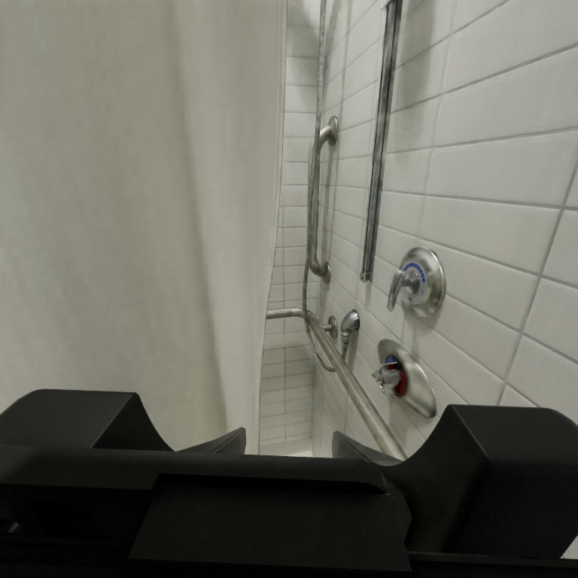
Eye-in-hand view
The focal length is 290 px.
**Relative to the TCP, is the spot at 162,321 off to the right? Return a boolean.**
false

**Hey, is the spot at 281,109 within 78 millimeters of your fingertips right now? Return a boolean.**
false

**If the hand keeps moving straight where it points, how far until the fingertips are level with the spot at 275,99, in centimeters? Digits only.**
4.9

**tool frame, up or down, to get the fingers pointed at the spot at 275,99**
up

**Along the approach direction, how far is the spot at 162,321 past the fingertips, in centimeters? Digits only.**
5.2

